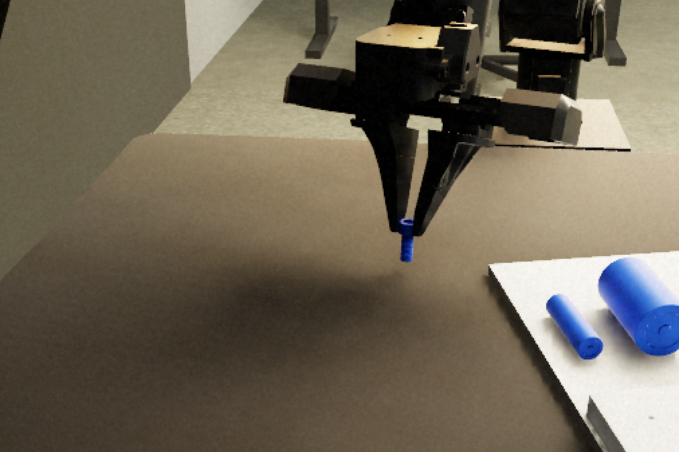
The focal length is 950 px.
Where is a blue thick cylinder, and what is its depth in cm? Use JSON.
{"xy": [656, 329], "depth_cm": 52.3}
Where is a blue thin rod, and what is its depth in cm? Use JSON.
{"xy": [560, 305], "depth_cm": 55.6}
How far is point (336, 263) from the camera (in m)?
0.653
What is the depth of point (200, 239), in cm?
69.0
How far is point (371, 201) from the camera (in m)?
0.745
